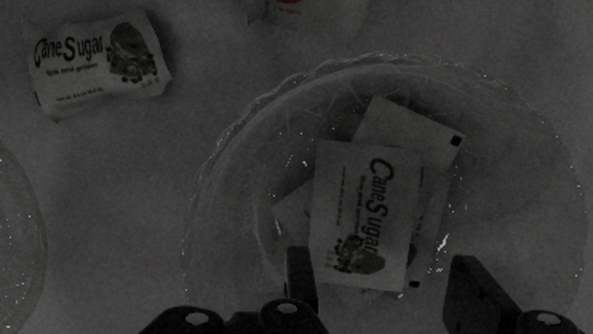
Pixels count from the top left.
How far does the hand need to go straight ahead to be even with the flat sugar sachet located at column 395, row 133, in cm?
4 centimetres
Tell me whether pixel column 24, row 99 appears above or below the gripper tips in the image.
above
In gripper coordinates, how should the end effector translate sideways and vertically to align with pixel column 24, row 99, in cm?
12 centimetres to the left / 4 centimetres up
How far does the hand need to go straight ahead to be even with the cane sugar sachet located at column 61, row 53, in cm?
5 centimetres
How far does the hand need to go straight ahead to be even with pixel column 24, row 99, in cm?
6 centimetres
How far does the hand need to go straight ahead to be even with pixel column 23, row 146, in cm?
6 centimetres
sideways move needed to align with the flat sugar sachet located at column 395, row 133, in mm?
12 millimetres to the right
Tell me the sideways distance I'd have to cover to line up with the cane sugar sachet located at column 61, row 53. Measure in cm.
10 centimetres to the left
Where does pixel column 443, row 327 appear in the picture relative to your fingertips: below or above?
below
